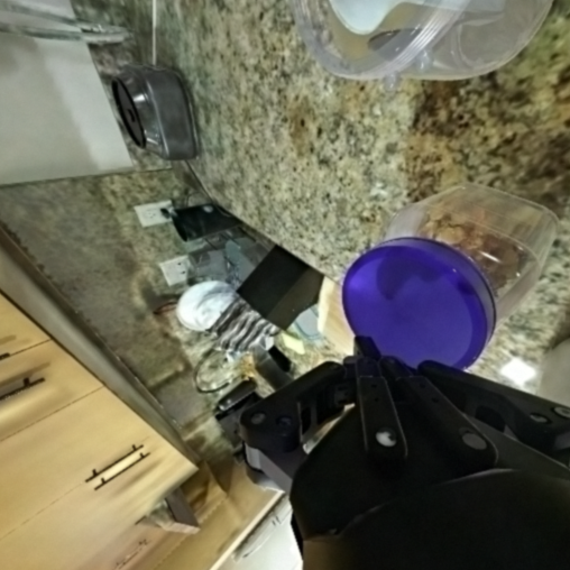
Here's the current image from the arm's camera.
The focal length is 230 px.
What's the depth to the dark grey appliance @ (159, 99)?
Roughly 58.2 centimeters
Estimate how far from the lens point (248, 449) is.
Roughly 7.8 centimeters
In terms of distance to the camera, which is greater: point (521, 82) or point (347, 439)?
Point (521, 82)
